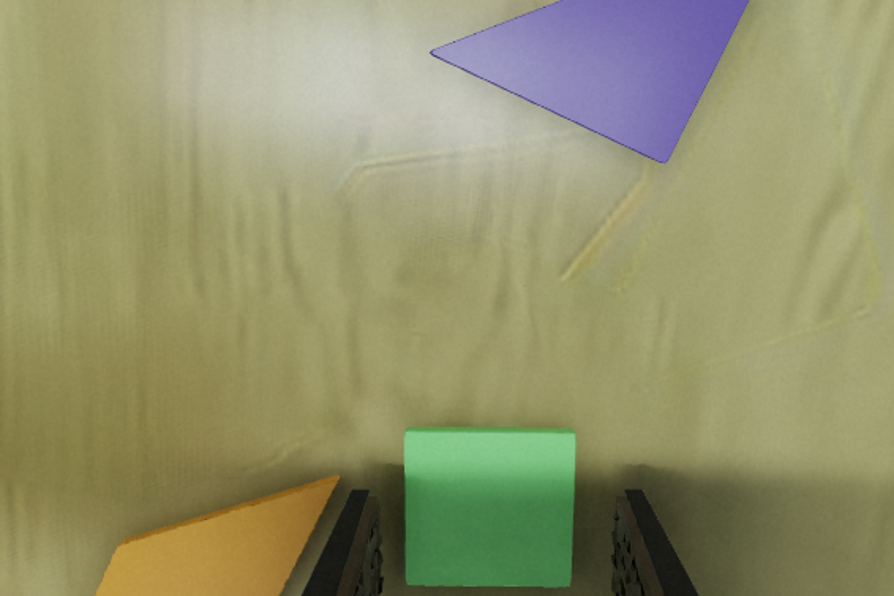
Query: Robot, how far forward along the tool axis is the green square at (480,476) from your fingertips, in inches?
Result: Still 0.5 inches.
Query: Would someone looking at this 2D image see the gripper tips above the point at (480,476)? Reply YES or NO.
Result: NO.
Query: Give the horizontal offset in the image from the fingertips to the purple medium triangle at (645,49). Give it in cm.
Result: It comes to 3.2 centimetres to the right.
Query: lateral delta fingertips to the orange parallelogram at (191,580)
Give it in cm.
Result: Estimate: 7.7 centimetres to the left.
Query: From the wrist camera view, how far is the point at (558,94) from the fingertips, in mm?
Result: The point at (558,94) is 103 millimetres away.
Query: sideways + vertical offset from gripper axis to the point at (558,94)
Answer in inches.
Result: Shift 0.5 inches to the right and 4.0 inches up.
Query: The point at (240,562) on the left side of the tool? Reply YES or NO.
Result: YES
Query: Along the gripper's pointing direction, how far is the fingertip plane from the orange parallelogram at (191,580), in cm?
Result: 1.2 centimetres in the pointing direction.
